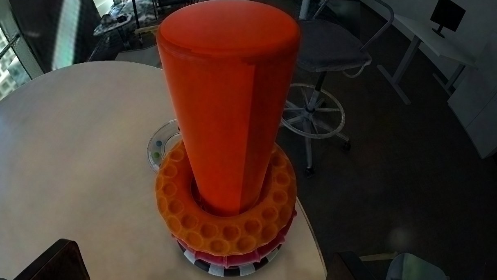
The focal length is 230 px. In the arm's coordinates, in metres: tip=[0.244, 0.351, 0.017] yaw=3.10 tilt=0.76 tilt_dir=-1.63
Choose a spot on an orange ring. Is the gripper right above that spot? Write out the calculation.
Orange ring: pixel (228, 236)
Spot straight below the gripper: (218, 274)
Offset right in the picture ≈ 0.009 m
Offset up in the picture ≈ 0.016 m
Picture right, in the arm's axes = (cos(yaw), sin(yaw)) = (cos(3.10), sin(3.10)) = (-0.999, 0.042)
Picture up, in the arm's axes = (-sin(yaw), cos(yaw)) = (-0.042, -0.999)
Move = offset right * picture right + offset up * picture up = 0.009 * (-0.999, 0.042) + 0.016 * (-0.042, -0.999) = (-0.010, -0.016) m
Target = tip + move = (0.244, 0.351) + (-0.010, -0.016) = (0.234, 0.335) m
Distance to move = sqrt((-0.010)^2 + (-0.016)^2) = 0.019 m
Lined up (within 0.02 m)? 0.019 < 0.02, so yes
